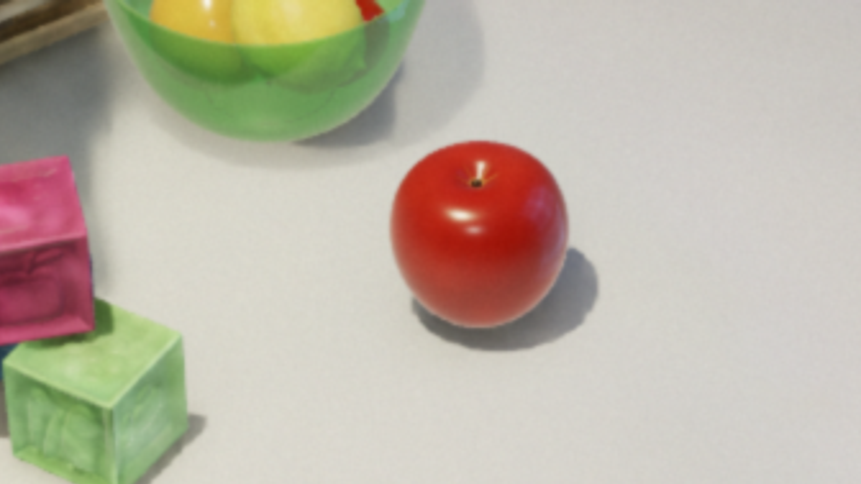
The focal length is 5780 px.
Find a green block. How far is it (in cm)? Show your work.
Position in the image: (129, 380)
Endpoints: (61, 475), (131, 312)
Size in the image = √((131 - 61)² + (475 - 312)²) = 177 px
True size ≈ 7.4 cm
Depth = focal length × true size / size in the image = 5780 × 7.4 / 177 = 241.6 cm
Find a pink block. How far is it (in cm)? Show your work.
Position in the image: (26, 257)
Endpoints: (6, 164), (33, 340)
Size in the image = √((33 - 6)² + (340 - 164)²) = 178 px
True size ≈ 7.4 cm
Depth = focal length × true size / size in the image = 5780 × 7.4 / 178 = 240.3 cm
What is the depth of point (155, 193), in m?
2.534
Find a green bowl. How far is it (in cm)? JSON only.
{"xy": [290, 78], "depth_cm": 248.6}
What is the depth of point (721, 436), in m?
2.403
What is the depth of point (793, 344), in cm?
244.1
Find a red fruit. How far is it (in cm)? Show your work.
Position in the image: (457, 234)
Endpoints: (479, 141), (479, 327)
Size in the image = 327 - 141 = 186 px
True size ≈ 7.8 cm
Depth = focal length × true size / size in the image = 5780 × 7.8 / 186 = 242.4 cm
